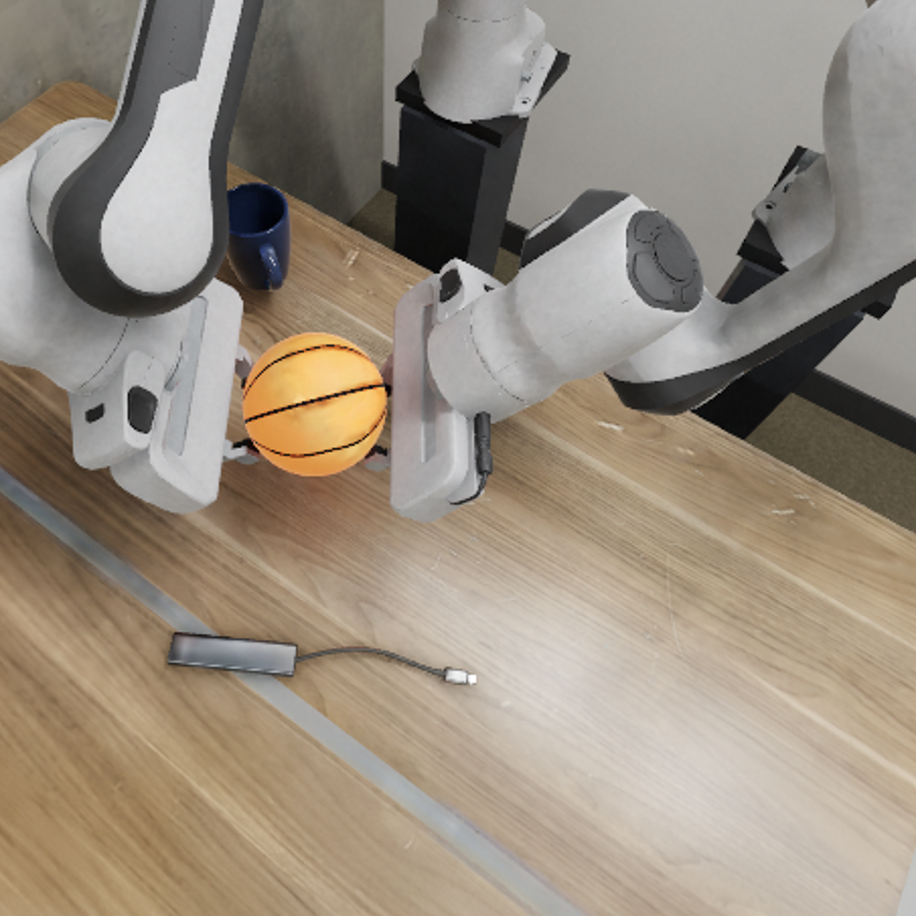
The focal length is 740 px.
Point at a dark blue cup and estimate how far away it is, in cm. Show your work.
Position in the image: (252, 250)
Opposite edges: (259, 182), (259, 289)
Apparent span = 289 - 182 = 107 px
Real span: about 12.2 cm
Distance = focal length * real span / apparent span = 740 * 12.2 / 107 = 84.4 cm
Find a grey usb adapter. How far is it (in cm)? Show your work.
Position in the image: (284, 665)
Opposite edges: (170, 647), (295, 660)
Apparent span = sqrt((295 - 170)^2 + (660 - 647)^2) = 126 px
Real span: about 11.1 cm
Distance = focal length * real span / apparent span = 740 * 11.1 / 126 = 65.2 cm
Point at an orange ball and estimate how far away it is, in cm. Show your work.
Position in the image: (333, 410)
Opposite edges: (243, 404), (387, 404)
Apparent span = 387 - 243 = 144 px
Real span: about 11.6 cm
Distance = focal length * real span / apparent span = 740 * 11.6 / 144 = 59.6 cm
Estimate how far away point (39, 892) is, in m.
0.57
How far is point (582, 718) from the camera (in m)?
0.64
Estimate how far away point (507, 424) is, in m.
0.79
